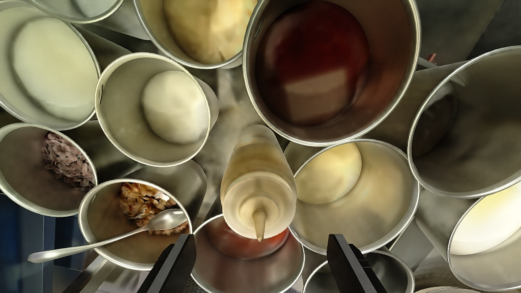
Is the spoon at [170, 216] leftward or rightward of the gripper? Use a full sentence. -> With the gripper as reference, the spoon sits to the left.
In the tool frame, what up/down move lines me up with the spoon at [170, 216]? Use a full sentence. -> The TCP, moving up or down in the end effector's frame to center on the spoon at [170, 216], needs to go 8.6 cm down.
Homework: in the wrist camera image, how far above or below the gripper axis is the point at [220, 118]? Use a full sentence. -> In the gripper frame, the vertical correction needed to align with the point at [220, 118] is 5.4 cm up.
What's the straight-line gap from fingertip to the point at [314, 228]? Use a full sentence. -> Distance from the claw tips to the point at [314, 228] is estimated at 17.7 cm.
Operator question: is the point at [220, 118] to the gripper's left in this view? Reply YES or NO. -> YES.
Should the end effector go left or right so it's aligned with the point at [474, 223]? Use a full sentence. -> The lateral correction needed for the point at [474, 223] is to the right.
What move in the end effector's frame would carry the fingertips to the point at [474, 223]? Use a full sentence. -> Measured from the fingertips in the gripper's frame, the point at [474, 223] lies 34.0 cm right, 10.2 cm down and 13.5 cm forward.
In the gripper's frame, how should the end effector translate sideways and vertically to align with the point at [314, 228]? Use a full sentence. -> The alignment correction needed for the point at [314, 228] in the gripper frame is 8.1 cm right and 10.0 cm down.
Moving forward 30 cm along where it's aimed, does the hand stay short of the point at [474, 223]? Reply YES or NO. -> NO.
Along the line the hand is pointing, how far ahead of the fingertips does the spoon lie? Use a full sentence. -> In the pointing direction, the distance still to close between the jaws and the spoon is 13.1 cm.
